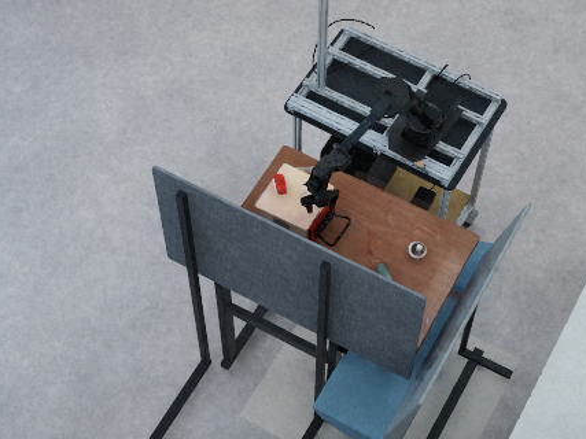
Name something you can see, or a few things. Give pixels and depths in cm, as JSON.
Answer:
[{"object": "wooden drawer", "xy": [317, 224], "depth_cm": 308.2}]

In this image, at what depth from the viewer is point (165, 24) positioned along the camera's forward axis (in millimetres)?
4438

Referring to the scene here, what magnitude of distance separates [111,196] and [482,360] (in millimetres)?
1358

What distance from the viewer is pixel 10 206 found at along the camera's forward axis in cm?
401.5

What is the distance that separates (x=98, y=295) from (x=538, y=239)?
1.467 meters

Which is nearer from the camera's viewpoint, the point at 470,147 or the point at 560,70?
the point at 470,147

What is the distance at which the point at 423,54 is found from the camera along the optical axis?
171.73 inches

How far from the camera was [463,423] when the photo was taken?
3.605m

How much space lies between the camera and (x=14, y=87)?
14.048ft

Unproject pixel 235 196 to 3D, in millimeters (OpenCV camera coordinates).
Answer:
(-197, -77, 4035)

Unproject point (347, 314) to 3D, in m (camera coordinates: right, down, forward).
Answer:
(0.137, 0.237, 2.944)

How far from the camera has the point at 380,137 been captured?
329.0cm

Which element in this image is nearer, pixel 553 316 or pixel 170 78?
pixel 553 316

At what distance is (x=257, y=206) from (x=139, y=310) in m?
0.896

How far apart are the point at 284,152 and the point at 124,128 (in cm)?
107.2

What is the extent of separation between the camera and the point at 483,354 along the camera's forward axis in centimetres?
372.5

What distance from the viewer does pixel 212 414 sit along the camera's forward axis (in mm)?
3620

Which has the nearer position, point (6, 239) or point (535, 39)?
point (6, 239)
